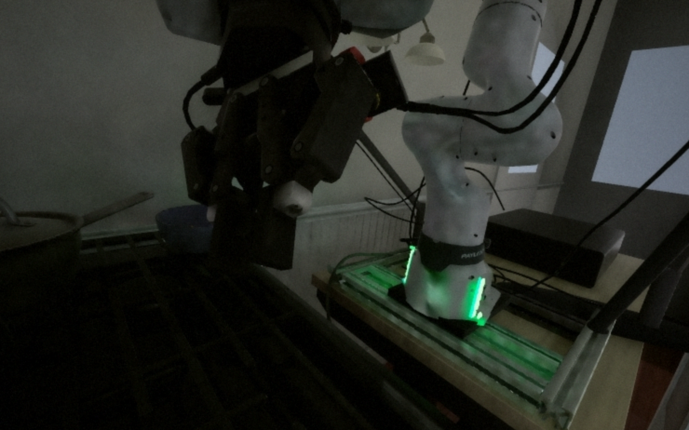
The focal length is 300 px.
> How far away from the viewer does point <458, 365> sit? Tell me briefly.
49.8 cm, roughly.
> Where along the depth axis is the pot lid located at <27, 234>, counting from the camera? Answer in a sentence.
The camera is 36.9 cm from the pot lid located at <27, 234>.
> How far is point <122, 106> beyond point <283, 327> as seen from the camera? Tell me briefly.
Roughly 20.3 cm.
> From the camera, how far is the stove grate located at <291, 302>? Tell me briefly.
46.9 cm or so.
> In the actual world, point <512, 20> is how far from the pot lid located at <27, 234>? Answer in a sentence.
I'd say 73.6 cm.
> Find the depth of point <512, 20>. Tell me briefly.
About 47.5 cm from the camera.
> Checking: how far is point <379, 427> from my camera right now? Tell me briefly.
Roughly 31.9 cm from the viewpoint.
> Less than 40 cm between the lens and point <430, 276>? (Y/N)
N
